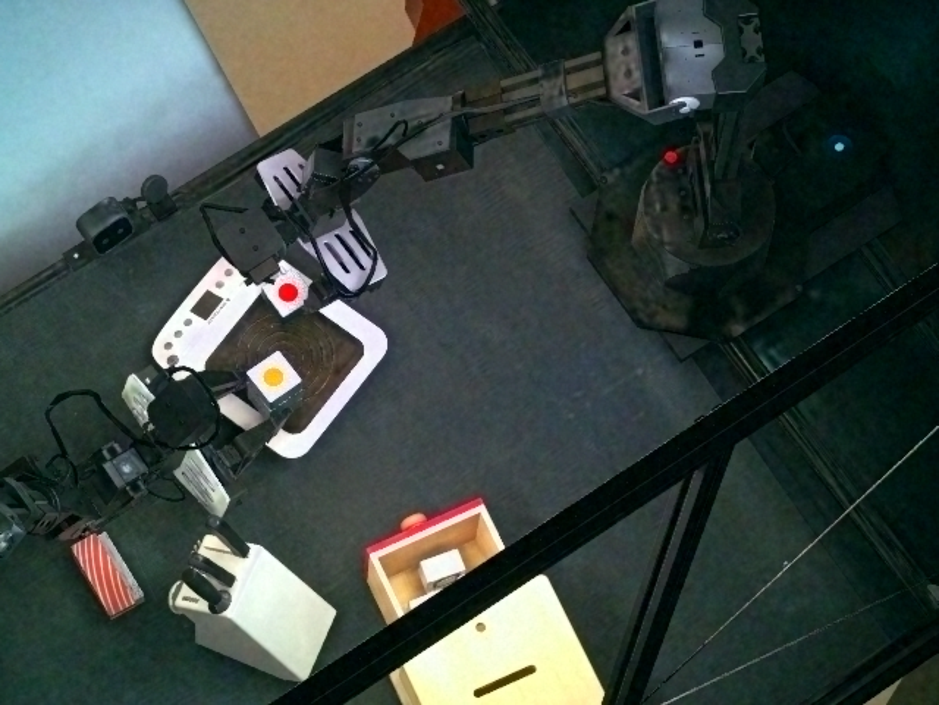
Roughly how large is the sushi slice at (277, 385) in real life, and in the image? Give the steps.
Real size ≈ 4.2 cm
Opposite edges: (261, 361), (287, 399)
Size in pixels = √((287 - 261)² + (399 - 361)²) = 46 px
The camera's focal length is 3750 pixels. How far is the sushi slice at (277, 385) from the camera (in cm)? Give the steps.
Depth = focal length × real size / size in pixels = 3750 × 4.2 / 46 = 342.4 cm
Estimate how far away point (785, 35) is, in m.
3.544
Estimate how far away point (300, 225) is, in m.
3.265
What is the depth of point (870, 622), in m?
3.436
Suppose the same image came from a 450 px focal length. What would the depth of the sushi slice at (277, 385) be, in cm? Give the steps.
Depth = focal length × real size / size in pixels = 450 × 4.2 / 46 = 41.1 cm
